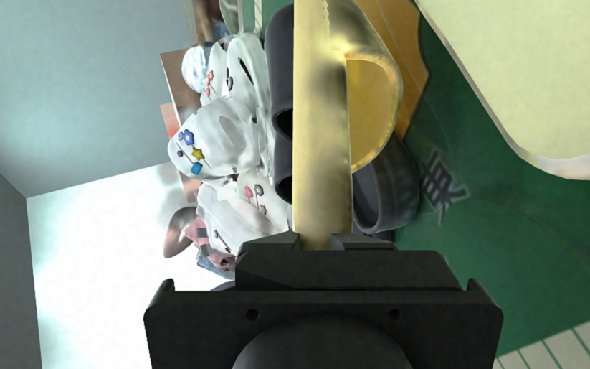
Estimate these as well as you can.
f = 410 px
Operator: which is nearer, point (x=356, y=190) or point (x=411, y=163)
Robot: point (x=411, y=163)
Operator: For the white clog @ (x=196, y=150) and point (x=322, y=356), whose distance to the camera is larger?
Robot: the white clog @ (x=196, y=150)
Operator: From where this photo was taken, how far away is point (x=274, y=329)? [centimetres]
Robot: 11.4 cm
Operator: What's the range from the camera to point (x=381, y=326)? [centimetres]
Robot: 11.6 cm
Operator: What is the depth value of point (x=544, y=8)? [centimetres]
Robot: 13.3 cm
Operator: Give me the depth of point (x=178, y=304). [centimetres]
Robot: 11.4 cm
